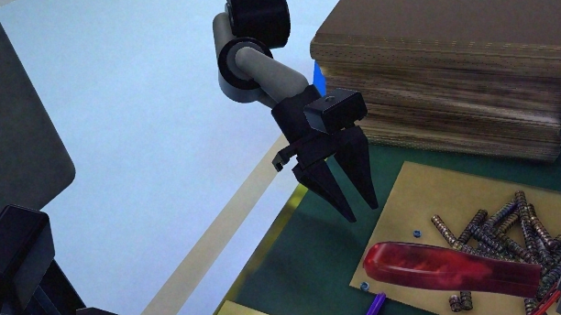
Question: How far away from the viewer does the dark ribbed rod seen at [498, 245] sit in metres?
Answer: Approximately 0.536 m.

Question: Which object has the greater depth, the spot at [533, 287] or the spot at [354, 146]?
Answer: The spot at [354, 146].

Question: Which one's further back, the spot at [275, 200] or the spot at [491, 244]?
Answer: The spot at [275, 200].

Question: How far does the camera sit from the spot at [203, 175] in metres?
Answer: Approximately 1.978 m.

